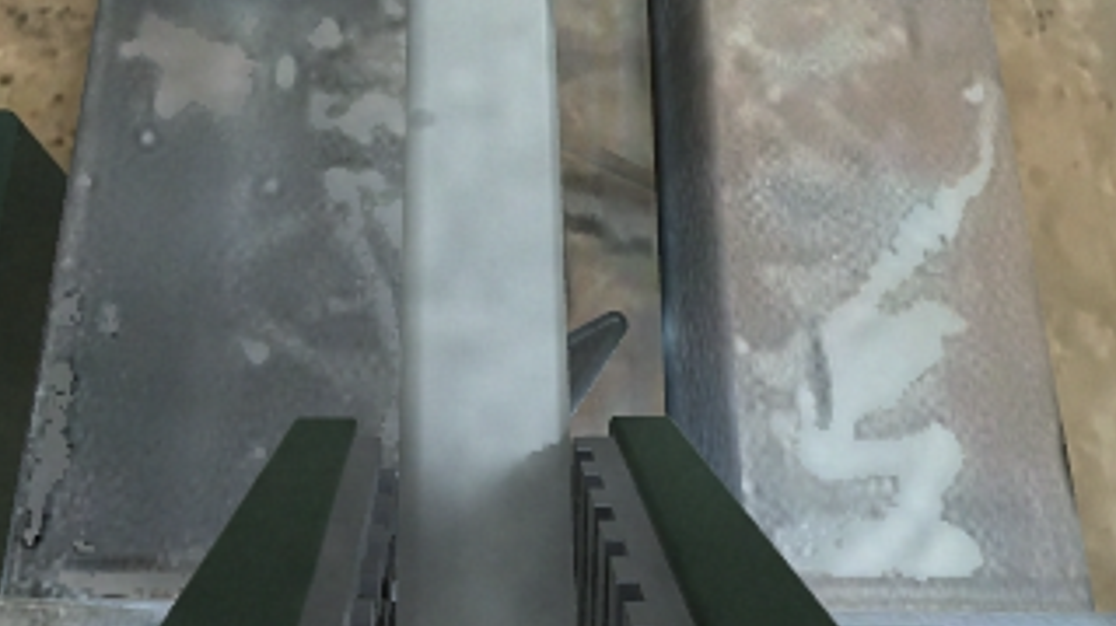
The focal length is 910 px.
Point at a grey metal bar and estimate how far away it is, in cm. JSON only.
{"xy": [505, 543], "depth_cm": 6.5}
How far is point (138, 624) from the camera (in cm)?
15.4
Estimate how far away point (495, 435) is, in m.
0.068
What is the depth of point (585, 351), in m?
0.184
